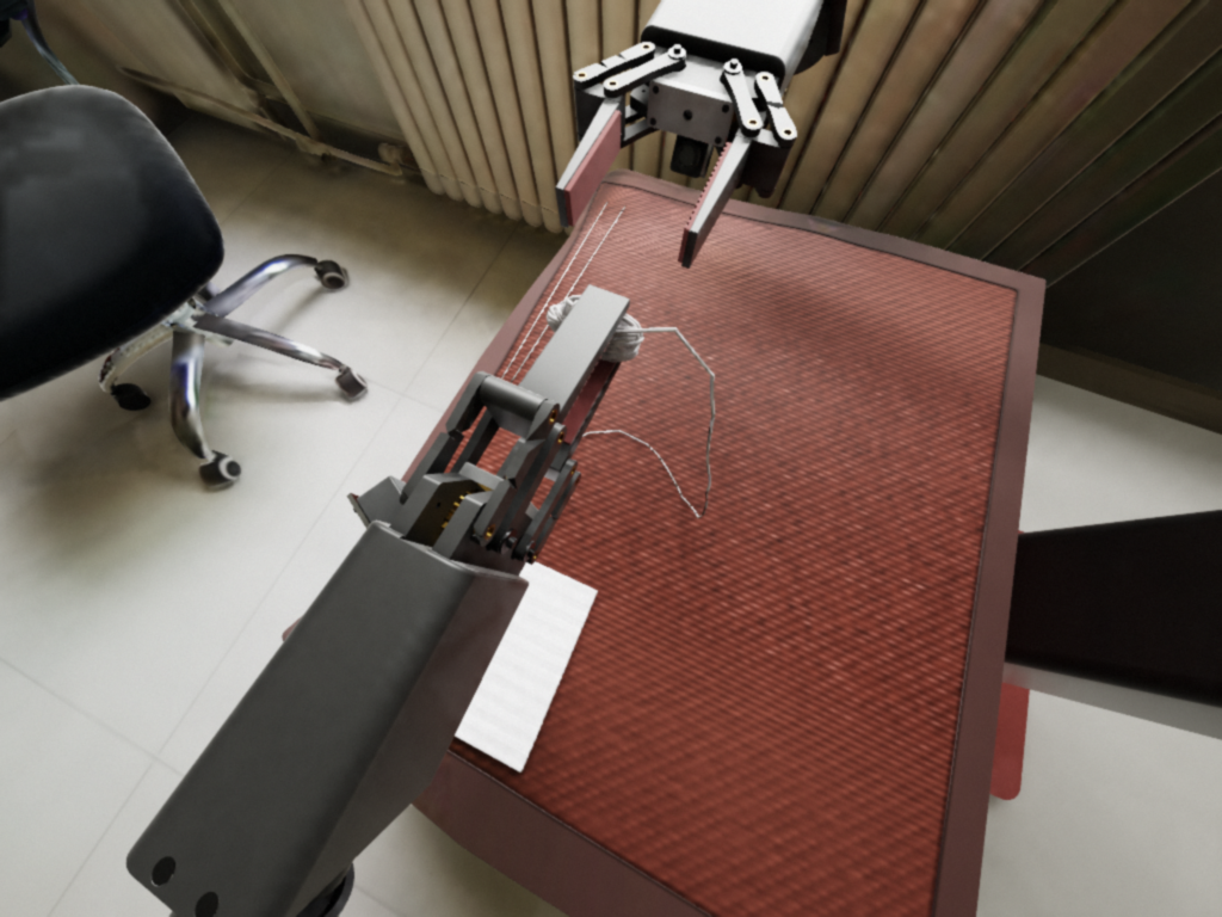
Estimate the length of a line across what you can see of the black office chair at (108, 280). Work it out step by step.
True size ≈ 39.4 cm
Edge pixels: (4, 401), (194, 181)
Size in the image = √((194 - 4)² + (401 - 181)²) = 291 px
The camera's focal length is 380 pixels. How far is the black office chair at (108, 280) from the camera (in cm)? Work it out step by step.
Distance from the camera = focal length × true size / size in the image = 380 × 39.4 / 291 = 51.5 cm
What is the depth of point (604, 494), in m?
0.412
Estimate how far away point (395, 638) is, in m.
0.108
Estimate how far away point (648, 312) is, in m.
0.486
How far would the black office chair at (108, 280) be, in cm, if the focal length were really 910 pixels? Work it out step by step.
Distance from the camera = focal length × true size / size in the image = 910 × 39.4 / 291 = 123.2 cm
